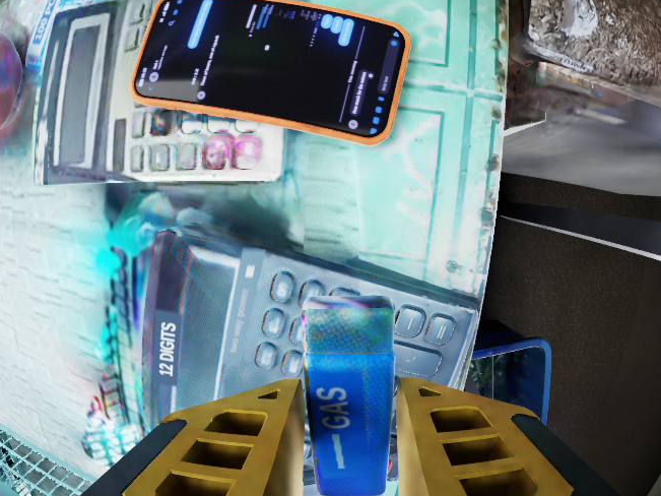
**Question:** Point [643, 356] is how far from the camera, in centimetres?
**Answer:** Approx. 92.7 centimetres

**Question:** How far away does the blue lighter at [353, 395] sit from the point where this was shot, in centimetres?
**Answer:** Approx. 7.8 centimetres

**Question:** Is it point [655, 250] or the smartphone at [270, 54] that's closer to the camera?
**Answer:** The smartphone at [270, 54]

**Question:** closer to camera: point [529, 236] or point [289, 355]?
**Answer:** Point [289, 355]

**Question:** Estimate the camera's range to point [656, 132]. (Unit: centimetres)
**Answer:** Approx. 25.1 centimetres

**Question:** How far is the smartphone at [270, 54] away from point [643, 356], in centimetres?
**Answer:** Approx. 151.0 centimetres

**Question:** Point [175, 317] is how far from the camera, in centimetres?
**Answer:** Approx. 19.5 centimetres

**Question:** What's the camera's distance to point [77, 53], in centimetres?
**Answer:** Approx. 18.0 centimetres

